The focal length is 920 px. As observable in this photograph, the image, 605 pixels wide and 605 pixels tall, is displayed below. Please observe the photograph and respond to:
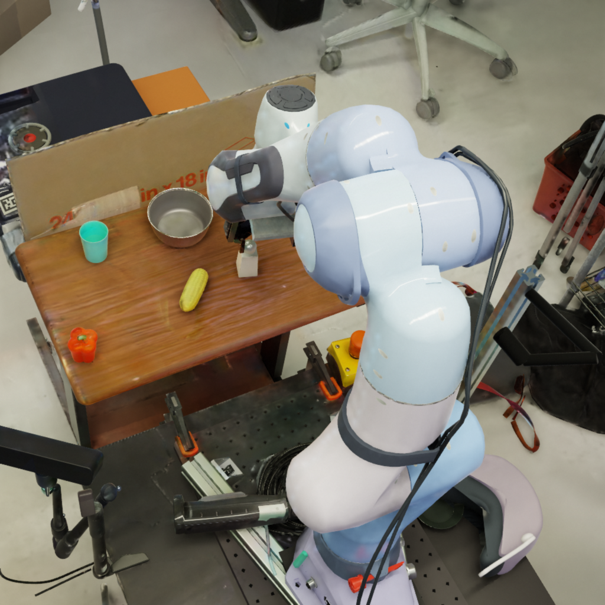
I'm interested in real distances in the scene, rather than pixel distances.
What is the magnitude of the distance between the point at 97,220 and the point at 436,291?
994 millimetres

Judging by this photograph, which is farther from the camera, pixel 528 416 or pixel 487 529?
pixel 528 416

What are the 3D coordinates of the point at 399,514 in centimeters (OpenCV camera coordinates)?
(11.1, 24.1, 104.1)

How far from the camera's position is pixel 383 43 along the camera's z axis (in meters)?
3.263

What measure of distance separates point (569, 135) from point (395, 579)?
220.6 cm

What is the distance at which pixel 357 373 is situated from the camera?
97.1cm

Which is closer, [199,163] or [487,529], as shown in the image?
[487,529]

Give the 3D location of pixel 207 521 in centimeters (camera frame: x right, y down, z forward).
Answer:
(-14.0, 32.3, 134.6)

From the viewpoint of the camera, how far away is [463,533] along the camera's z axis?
1480 millimetres

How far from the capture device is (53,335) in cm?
154.4

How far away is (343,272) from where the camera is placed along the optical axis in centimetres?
87.1

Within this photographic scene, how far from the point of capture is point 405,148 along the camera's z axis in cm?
94.2

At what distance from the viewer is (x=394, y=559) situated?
1.258m

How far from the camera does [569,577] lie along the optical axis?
220.7cm

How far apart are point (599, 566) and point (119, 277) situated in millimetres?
1395

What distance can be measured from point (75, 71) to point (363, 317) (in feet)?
4.219

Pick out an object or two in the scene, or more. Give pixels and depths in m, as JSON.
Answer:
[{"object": "white swivel chair", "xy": [411, 7], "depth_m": 3.064}, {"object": "white salt shaker", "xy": [246, 263], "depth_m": 1.627}, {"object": "clamp", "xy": [312, 355], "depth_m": 1.584}, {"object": "folded tripod", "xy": [588, 171], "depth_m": 2.403}]

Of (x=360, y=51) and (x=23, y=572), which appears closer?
(x=23, y=572)
